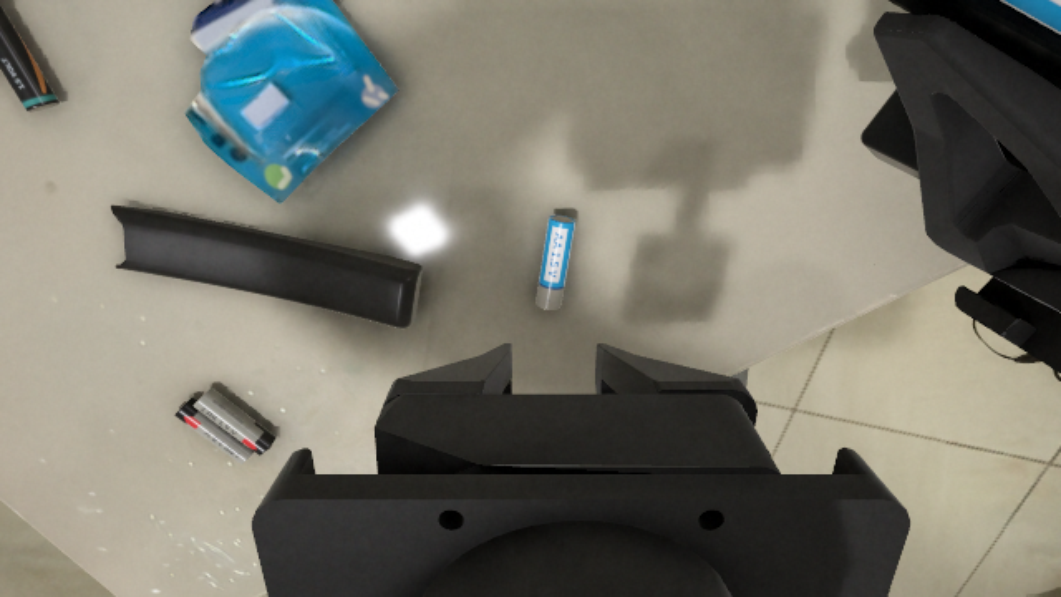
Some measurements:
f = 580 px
how long the black battery cover in real life Answer: 15.4 cm
Tell me the distance from the camera to the blue packet. Answer: 27.4 cm
Can you estimate how wide the black battery cover actually is? Answer: 3.4 cm
